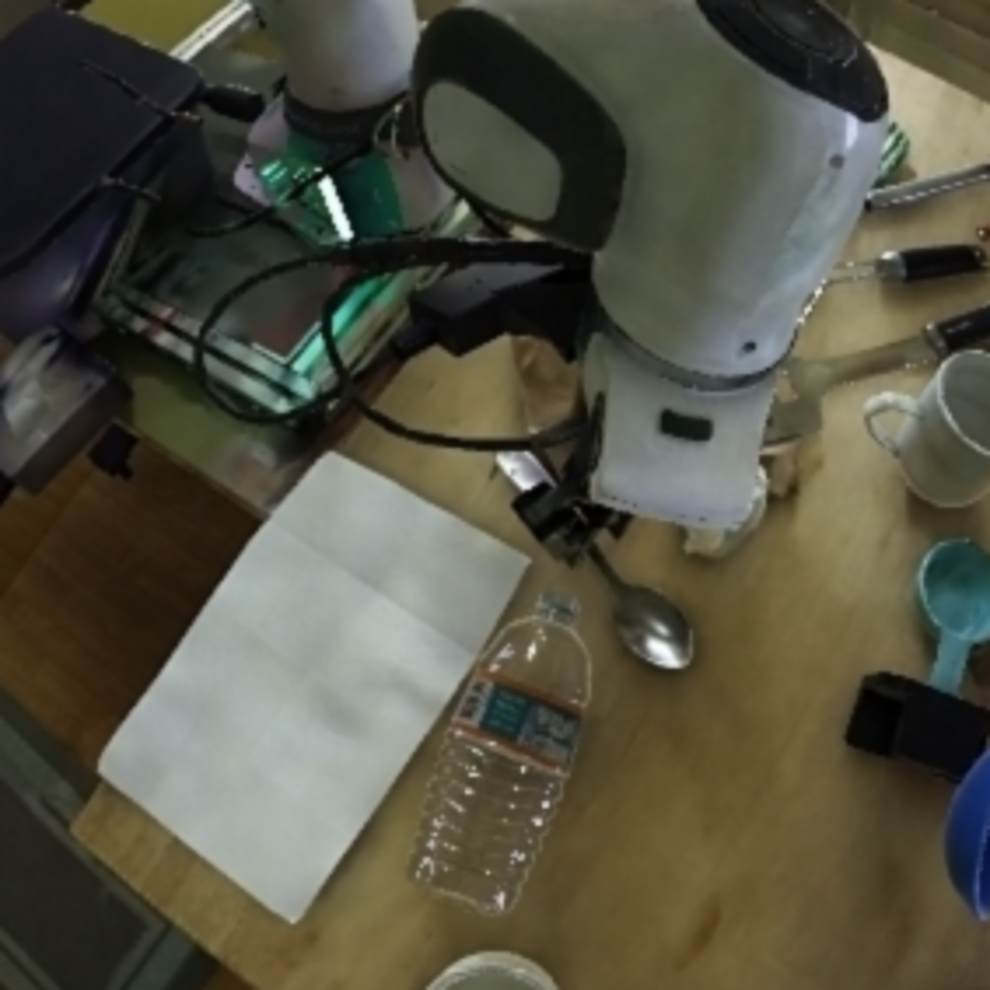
Input: Whats the length of the white paper sheet near [393, 631]
[1] 47.5 cm
[2] 16.1 cm
[3] 9.4 cm
[4] 27.7 cm
Output: [4]
Input: Estimate the physical length of the plastic water bottle near [453, 851] from the picture.
[1] 5.9 cm
[2] 13.0 cm
[3] 19.3 cm
[4] 8.7 cm
Output: [3]
Input: Camera distance of the white paper sheet near [393, 631]?
[1] 53.6 cm
[2] 243.8 cm
[3] 519.8 cm
[4] 114.3 cm
Output: [1]
Input: What would you say the width of the white paper sheet near [393, 631] is?
[1] 34.9 cm
[2] 8.5 cm
[3] 17.2 cm
Output: [3]
